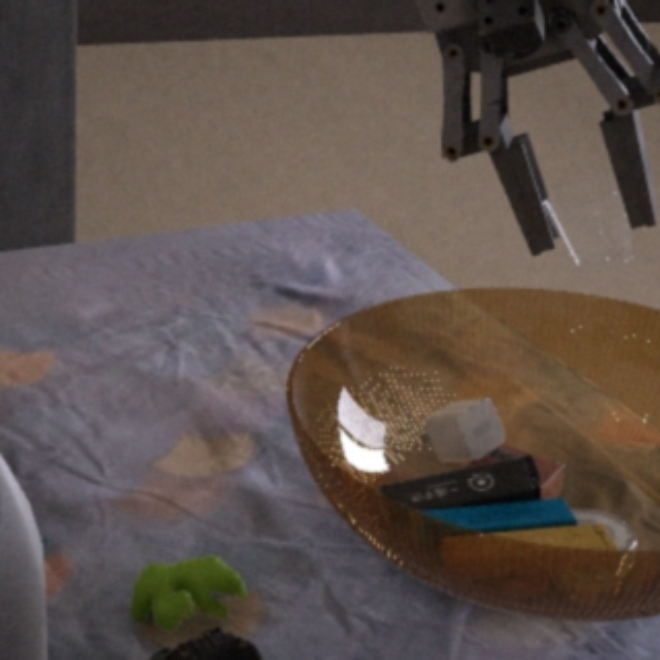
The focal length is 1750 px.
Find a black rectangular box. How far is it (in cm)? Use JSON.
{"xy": [500, 487], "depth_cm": 86.1}
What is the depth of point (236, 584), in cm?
78.7
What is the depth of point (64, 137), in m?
1.334
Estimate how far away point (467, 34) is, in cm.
83.3
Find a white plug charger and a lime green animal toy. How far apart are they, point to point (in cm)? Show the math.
White plug charger: at (446, 425), depth: about 90.0 cm
Lime green animal toy: at (201, 578), depth: about 78.5 cm
Difference across the image: about 12.9 cm
Depth difference = 90.0 - 78.5 = 11.5 cm
Total distance = sqrt(difference across the image^2 + depth difference^2) = sqrt(12.9^2 + 11.5^2) = 17.3 cm
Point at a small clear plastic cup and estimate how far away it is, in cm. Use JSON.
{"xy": [595, 229], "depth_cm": 85.4}
